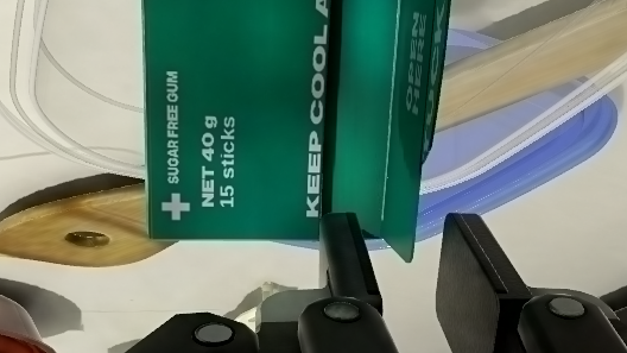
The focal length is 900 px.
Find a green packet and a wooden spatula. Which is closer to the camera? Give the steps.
Green packet: at (282, 118), depth ≈ 19.9 cm
Wooden spatula: at (131, 239), depth ≈ 38.1 cm
Depths: 19.9 < 38.1
Answer: green packet
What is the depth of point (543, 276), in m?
0.486
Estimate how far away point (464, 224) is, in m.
0.160
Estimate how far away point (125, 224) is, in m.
0.364
